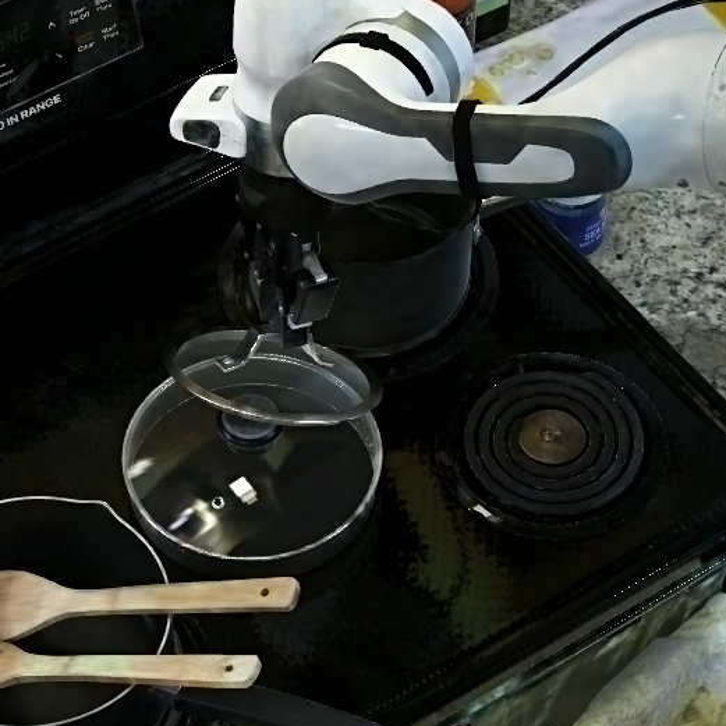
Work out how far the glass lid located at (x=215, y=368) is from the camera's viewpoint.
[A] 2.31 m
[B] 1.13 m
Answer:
[A] 2.31 m
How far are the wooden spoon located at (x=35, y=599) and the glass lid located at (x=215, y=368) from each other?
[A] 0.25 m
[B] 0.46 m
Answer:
[A] 0.25 m
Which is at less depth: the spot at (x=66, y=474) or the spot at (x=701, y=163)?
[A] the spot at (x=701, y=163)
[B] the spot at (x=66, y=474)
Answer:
[A] the spot at (x=701, y=163)
